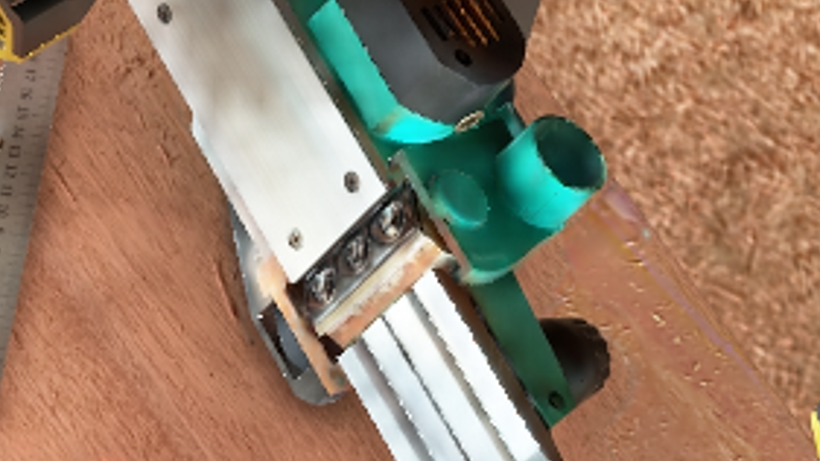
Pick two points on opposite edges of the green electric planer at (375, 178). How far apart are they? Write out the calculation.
True size: about 14.4 cm
Endpoints: (239, 256), (516, 98)
Size in the image = sqrt((516 - 239)^2 + (256 - 98)^2) = 319 px
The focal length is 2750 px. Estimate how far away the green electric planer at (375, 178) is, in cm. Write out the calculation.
Distance = focal length * true size / size in the image = 2750 * 14.4 / 319 = 124.1 cm
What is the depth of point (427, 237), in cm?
113.4
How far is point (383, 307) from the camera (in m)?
1.160
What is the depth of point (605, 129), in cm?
210.7
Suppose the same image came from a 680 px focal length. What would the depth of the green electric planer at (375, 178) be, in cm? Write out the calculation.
Distance = focal length * true size / size in the image = 680 * 14.4 / 319 = 30.7 cm
